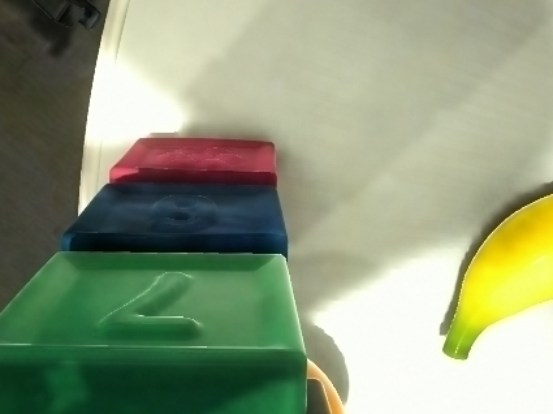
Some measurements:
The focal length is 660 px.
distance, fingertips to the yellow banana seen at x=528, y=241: 6.7 inches.
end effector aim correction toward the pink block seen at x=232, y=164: 0.6 inches to the right, 1.4 inches up.
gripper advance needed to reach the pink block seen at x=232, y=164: 4.3 inches.
